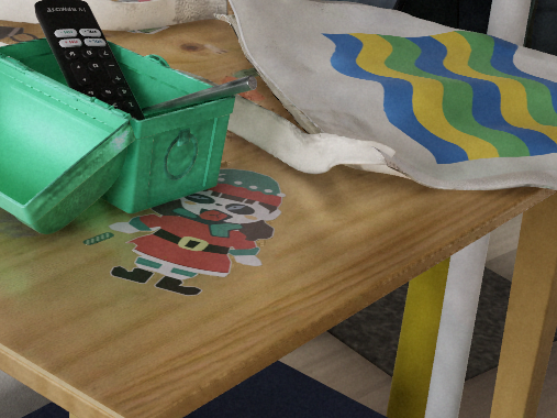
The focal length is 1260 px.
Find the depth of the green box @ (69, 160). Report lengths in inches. Looks like 28.1 inches.
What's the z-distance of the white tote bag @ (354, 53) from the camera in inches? Around 39.0 inches.
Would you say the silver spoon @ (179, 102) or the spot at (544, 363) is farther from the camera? Looks like the spot at (544, 363).
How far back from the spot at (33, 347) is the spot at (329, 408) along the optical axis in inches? Estimated 36.0 inches.
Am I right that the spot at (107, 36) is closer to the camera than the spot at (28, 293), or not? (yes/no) no
